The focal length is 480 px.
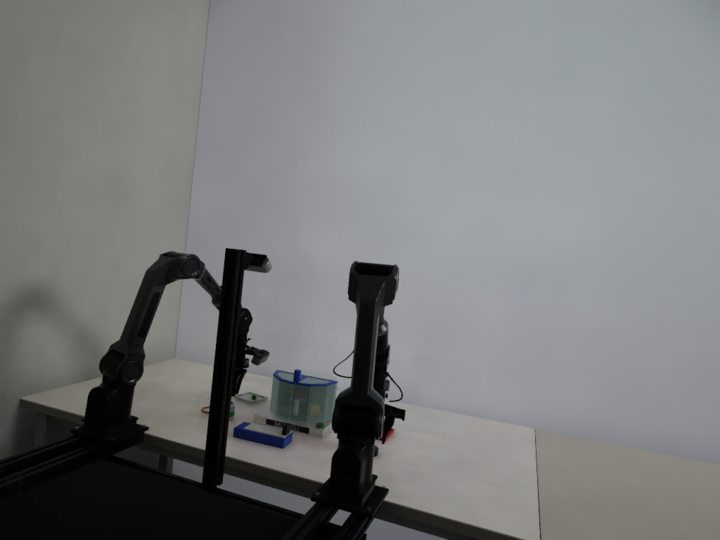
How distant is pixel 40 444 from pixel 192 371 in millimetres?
534

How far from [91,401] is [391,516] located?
0.721 metres

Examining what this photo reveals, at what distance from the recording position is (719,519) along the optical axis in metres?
1.061

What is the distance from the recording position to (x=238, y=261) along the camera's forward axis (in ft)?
3.158

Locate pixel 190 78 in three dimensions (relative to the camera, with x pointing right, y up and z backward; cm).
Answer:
(-66.4, 75.2, -187.4)

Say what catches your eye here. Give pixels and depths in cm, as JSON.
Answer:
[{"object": "rectangular block", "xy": [242, 433], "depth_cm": 121.4}]

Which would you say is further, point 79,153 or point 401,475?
point 79,153

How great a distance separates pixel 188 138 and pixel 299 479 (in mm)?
1413

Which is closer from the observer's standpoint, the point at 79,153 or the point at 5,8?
the point at 5,8

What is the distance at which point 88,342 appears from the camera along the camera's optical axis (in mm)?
1543

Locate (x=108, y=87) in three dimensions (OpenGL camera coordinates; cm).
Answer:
(-79.5, 57.7, -151.0)

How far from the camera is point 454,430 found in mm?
1454

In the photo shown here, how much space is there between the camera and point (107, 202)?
5.100 feet

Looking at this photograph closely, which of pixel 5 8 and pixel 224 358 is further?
pixel 5 8

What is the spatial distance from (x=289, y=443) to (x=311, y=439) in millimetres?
69

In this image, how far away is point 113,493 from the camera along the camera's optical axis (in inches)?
35.62

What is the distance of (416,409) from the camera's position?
1624 millimetres

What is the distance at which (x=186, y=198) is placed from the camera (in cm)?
193.0
